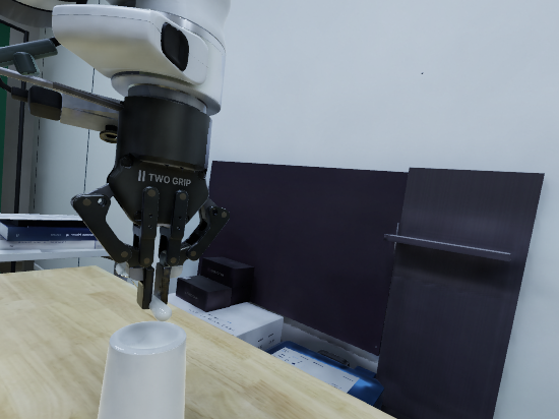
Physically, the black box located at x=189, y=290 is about 23 cm in length.
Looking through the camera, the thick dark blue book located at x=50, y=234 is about 91 cm away.
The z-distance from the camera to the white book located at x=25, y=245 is 88 cm.
